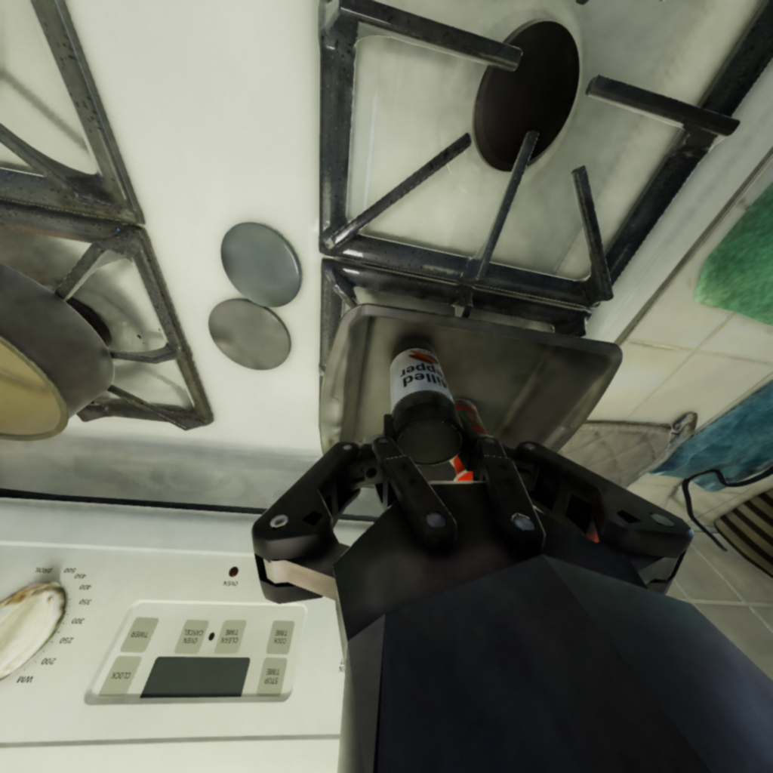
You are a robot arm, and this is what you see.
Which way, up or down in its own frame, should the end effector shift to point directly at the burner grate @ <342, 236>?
up

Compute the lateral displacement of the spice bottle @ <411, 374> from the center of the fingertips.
0.008 m left

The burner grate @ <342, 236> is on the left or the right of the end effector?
left

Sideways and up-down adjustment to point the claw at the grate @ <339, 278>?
0.064 m left, 0.109 m up

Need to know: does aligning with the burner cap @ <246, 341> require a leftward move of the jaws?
yes

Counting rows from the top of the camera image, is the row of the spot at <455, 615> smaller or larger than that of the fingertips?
larger

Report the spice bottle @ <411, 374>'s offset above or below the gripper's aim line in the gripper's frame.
0.037 m up

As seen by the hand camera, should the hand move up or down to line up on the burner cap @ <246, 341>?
up

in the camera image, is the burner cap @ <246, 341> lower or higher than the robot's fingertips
higher

